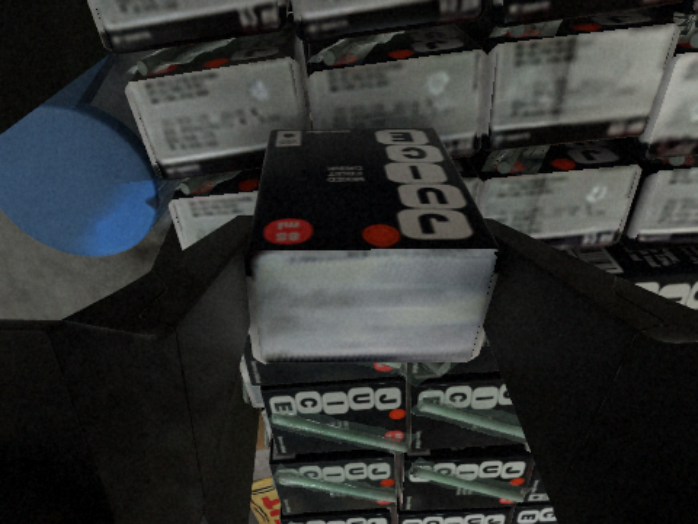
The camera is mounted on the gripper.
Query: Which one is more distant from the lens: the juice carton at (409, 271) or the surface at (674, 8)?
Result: It's the surface at (674, 8).
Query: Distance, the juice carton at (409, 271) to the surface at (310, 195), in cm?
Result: I'd say 2.8 cm.
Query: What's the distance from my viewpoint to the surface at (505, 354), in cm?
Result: I'd estimate 9.5 cm.
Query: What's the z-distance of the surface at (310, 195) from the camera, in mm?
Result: Maybe 105 mm.
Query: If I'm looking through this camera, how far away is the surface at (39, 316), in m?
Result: It's roughly 1.449 m from the lens.
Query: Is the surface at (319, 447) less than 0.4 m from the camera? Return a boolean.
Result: True
